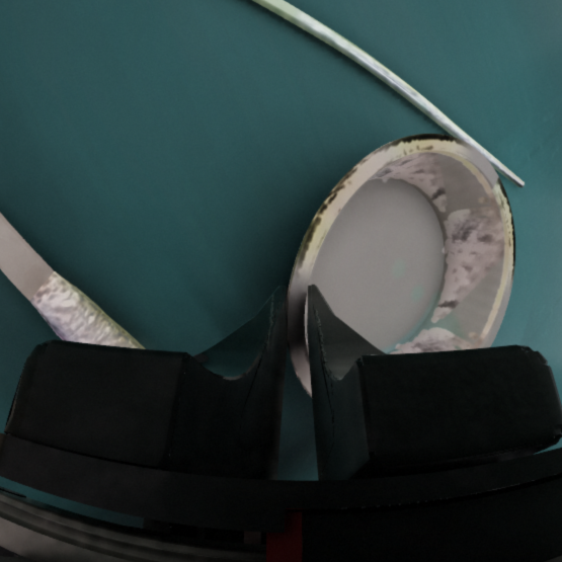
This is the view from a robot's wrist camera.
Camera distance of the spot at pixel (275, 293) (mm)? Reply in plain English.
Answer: The spot at pixel (275, 293) lies at roughly 133 mm from the camera.
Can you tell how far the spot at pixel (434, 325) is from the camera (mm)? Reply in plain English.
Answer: Seen from the camera, the spot at pixel (434, 325) lies at a depth of 212 mm.
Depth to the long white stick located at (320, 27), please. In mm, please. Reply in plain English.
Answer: The estimated depth of the long white stick located at (320, 27) from the camera is 154 mm.
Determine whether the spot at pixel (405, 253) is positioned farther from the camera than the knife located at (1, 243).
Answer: yes
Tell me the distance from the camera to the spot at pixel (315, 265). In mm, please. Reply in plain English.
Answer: The distance from the camera to the spot at pixel (315, 265) comes out to 176 mm.
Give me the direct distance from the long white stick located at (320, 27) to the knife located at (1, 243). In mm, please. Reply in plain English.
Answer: As the crow flies, the long white stick located at (320, 27) to the knife located at (1, 243) is 168 mm.
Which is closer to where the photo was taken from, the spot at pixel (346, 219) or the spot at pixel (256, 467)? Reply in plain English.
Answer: In the comparison between the spot at pixel (346, 219) and the spot at pixel (256, 467), the closer to the camera is the spot at pixel (256, 467).
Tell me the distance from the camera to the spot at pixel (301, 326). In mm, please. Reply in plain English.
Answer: The spot at pixel (301, 326) lies at roughly 140 mm from the camera.
